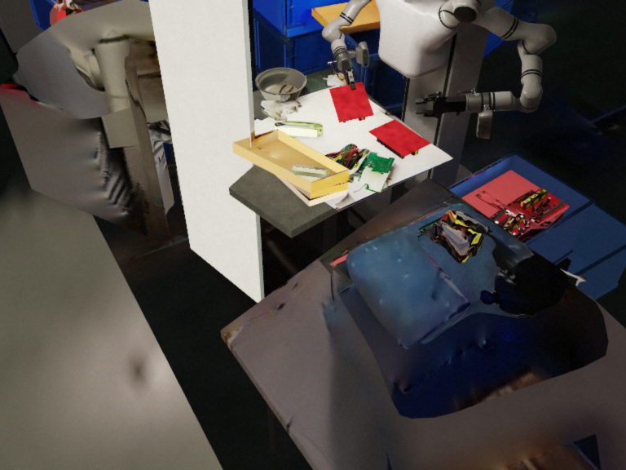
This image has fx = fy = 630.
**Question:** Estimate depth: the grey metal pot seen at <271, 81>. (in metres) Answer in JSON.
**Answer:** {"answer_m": 2.5}

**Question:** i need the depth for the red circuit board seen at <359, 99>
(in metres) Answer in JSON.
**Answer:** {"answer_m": 2.3}

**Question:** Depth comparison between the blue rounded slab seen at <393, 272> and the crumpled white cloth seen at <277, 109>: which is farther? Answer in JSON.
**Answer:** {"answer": "crumpled white cloth"}

